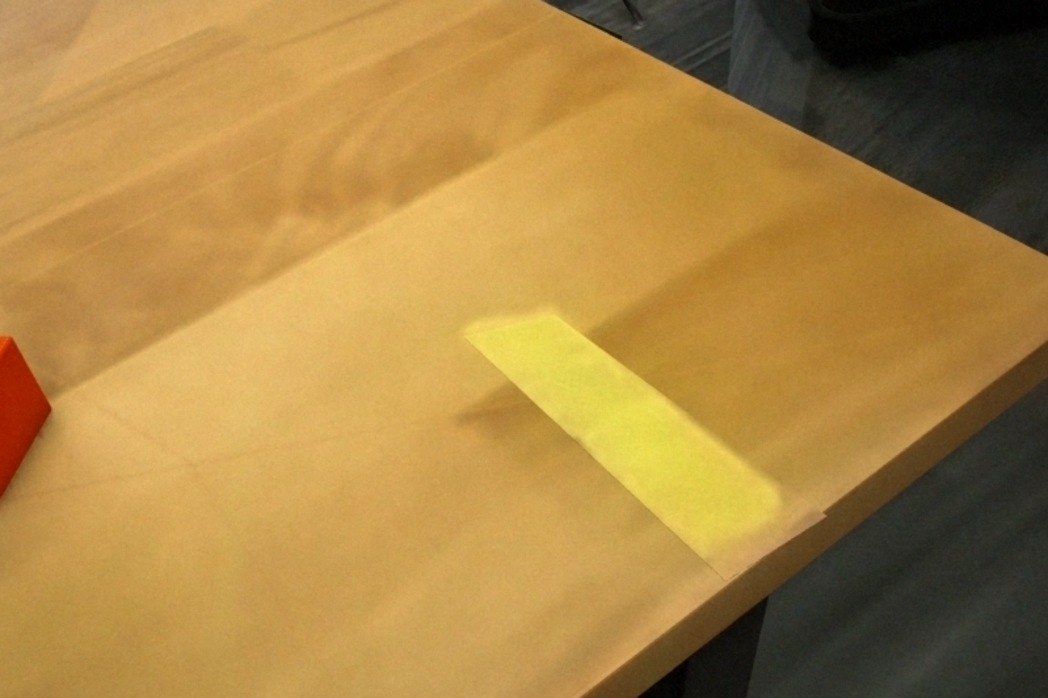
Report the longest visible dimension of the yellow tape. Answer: Looks like 9 centimetres.
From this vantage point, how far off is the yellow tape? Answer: Approximately 22 centimetres.
